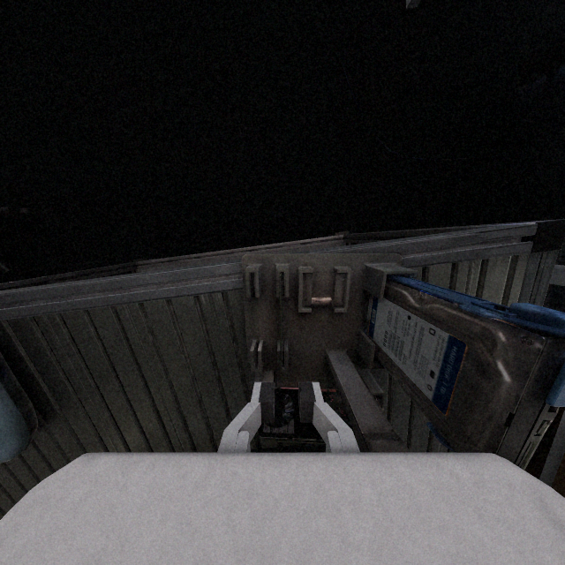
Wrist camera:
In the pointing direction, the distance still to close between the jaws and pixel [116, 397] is 4.6 inches.
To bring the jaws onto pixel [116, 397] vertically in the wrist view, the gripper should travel 5.9 inches down.
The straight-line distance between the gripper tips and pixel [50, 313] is 13.9 inches.
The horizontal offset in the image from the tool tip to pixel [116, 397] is 11.0 inches left.
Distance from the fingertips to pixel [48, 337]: 14.6 inches.
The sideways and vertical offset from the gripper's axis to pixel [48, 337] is 13.8 inches left and 1.4 inches down.
